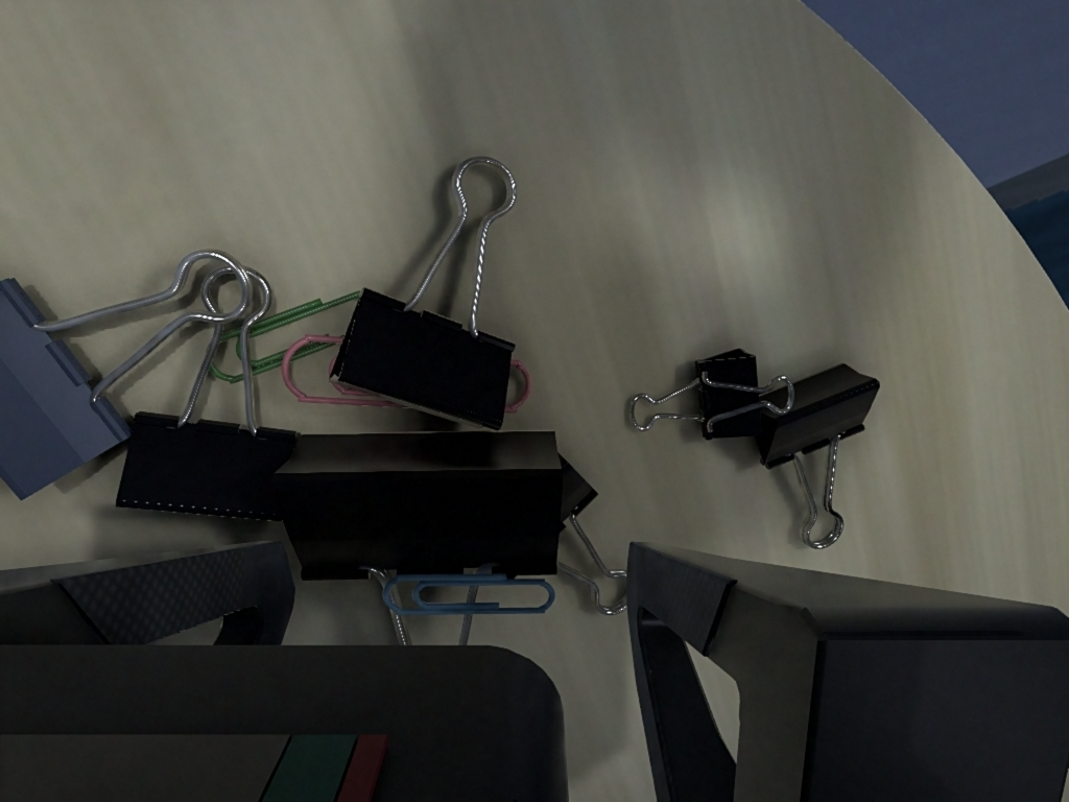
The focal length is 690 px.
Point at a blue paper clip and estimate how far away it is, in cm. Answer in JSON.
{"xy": [464, 580], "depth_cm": 13.5}
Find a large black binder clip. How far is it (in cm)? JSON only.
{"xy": [321, 489], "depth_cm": 12.0}
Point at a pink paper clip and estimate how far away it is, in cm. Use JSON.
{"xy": [347, 401], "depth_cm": 13.8}
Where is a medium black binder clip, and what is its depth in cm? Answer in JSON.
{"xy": [239, 464], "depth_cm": 12.9}
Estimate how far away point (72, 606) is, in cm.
7.1
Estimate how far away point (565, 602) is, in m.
0.167
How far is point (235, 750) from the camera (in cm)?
3.8
